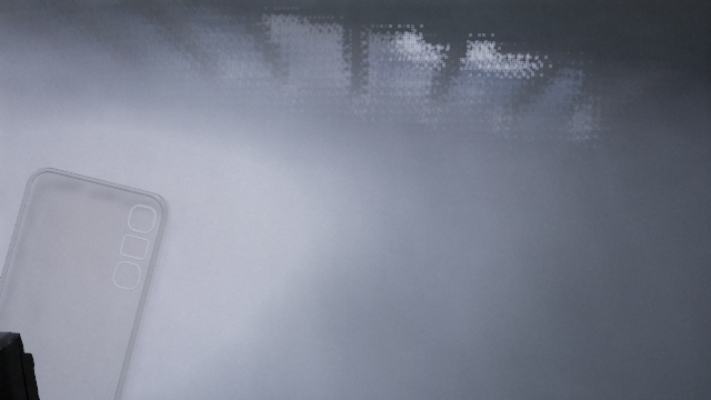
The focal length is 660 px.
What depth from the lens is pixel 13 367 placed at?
0.08 meters

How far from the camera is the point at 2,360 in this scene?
0.08 m

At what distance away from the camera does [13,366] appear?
0.262 ft

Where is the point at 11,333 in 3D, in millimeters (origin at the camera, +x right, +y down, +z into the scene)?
(-42, 17, 82)

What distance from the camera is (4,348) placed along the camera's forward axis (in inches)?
3.03

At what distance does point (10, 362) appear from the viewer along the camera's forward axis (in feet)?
0.26

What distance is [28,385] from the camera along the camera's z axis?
0.278ft

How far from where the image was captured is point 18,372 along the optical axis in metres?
0.08

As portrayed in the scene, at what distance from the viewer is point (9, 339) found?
80 mm

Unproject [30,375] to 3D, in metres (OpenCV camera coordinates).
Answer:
(-0.042, 0.023, 0.086)

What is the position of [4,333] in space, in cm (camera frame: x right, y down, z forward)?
(-4.3, 1.6, 8.1)

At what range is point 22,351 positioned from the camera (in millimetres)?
83
